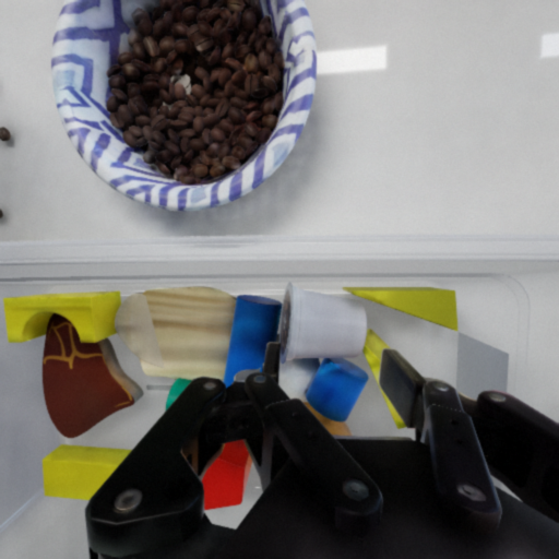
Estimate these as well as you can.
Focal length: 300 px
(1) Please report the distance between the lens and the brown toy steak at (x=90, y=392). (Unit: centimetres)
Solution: Approximately 21.0 cm.
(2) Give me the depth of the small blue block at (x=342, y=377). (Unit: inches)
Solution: 7.1 in or so.
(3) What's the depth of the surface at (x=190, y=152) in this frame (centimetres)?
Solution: Around 19.2 cm.
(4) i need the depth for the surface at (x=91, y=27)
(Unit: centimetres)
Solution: That's 17.1 cm.
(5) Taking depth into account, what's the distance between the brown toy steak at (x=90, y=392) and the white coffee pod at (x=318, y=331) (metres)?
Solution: My estimate is 0.170 m.
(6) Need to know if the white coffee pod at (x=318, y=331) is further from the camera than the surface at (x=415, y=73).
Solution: no
